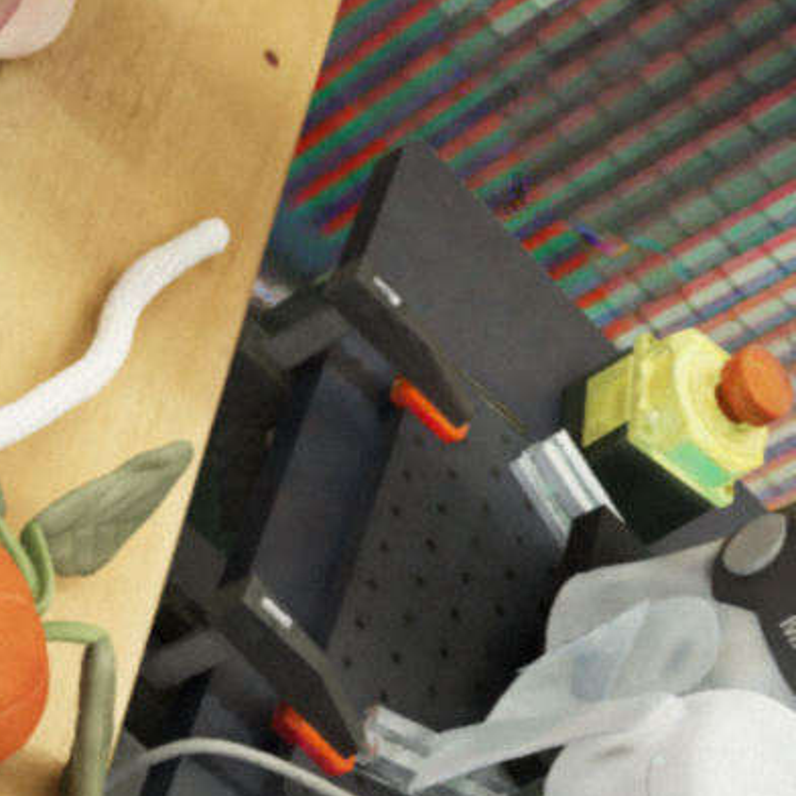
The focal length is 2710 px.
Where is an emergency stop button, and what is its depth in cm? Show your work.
Pixel: (658, 417)
Endpoints: (633, 341), (732, 487)
Apparent span = sqrt((732 - 633)^2 + (487 - 341)^2) = 176 px
Actual span ≈ 9.4 cm
Depth = focal length * actual span / apparent span = 2710 * 9.4 / 176 = 144.7 cm
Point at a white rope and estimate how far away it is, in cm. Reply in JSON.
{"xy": [72, 390], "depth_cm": 95.6}
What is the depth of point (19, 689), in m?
0.85
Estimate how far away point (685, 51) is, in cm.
216.7
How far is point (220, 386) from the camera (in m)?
1.09
